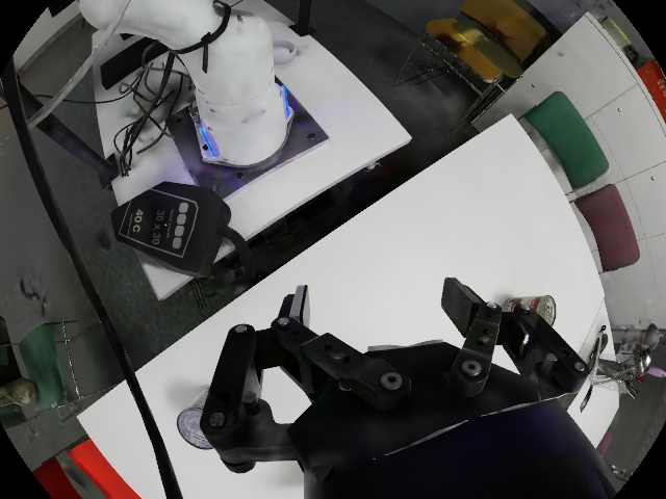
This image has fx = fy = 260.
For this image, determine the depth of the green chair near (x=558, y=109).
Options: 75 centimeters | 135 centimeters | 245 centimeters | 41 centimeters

75 centimeters

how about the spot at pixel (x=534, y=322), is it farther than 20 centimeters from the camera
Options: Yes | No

No

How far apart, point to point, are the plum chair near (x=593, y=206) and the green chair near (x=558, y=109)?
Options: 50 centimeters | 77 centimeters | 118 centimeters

50 centimeters

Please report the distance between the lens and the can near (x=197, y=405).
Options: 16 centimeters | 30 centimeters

30 centimeters

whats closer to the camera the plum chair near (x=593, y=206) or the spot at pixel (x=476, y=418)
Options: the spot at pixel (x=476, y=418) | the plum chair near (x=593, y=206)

the spot at pixel (x=476, y=418)

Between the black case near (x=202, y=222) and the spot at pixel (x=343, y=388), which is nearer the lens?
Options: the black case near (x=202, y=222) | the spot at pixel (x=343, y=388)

the spot at pixel (x=343, y=388)

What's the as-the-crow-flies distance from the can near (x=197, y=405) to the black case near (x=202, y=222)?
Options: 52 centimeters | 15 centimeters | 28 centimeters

28 centimeters

